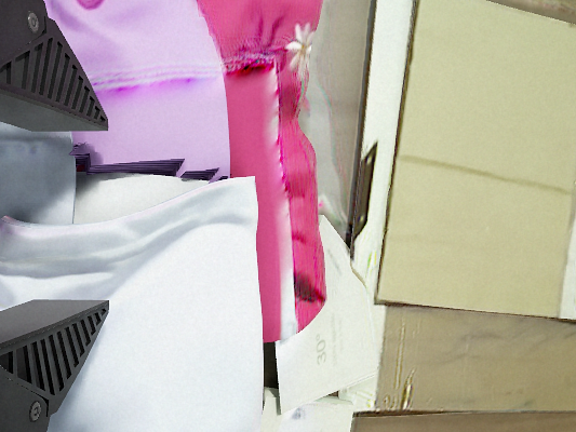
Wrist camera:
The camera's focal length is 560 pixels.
Relative to pixel <93, 115>, pixel <79, 165> is further back by 4.4 centimeters.
Pixel <187, 304> appears at a camera distance of 23.1 centimeters.
The distance of pixel <93, 115> from pixel <187, 304> is about 8.5 centimeters.
